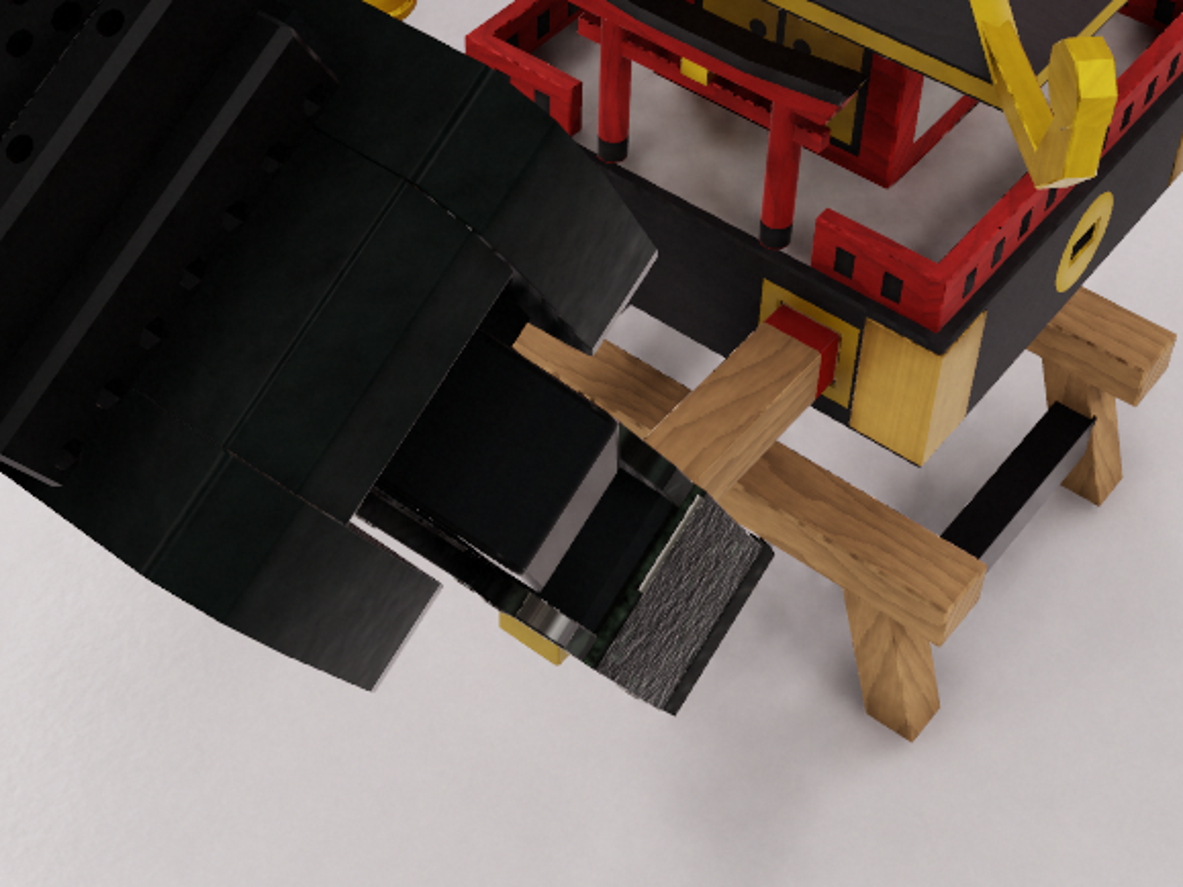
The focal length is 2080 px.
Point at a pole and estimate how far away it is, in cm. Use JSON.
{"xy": [718, 407], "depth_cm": 36.5}
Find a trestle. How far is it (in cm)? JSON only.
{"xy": [777, 497], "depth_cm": 43.1}
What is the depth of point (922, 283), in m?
0.362
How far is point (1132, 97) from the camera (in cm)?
40.2
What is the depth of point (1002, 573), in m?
0.480
